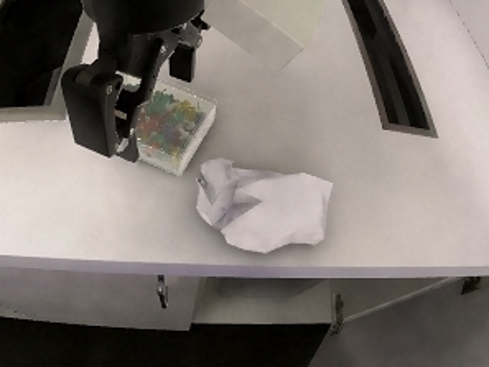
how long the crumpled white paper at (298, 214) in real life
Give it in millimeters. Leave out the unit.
96
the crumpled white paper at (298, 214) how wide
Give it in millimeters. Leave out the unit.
60
